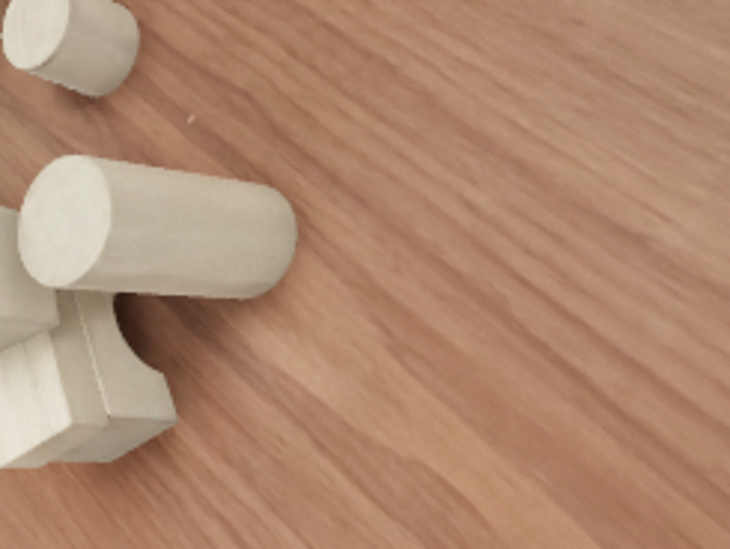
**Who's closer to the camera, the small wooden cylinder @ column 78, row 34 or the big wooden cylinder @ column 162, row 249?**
The big wooden cylinder.

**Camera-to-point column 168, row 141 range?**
29.6cm.

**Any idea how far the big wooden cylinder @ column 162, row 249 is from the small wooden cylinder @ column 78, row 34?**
9.0cm.

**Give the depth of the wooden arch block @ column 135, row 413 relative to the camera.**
26.2cm.

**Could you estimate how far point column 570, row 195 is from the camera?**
23.4cm.

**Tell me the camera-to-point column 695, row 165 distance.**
22.3cm.

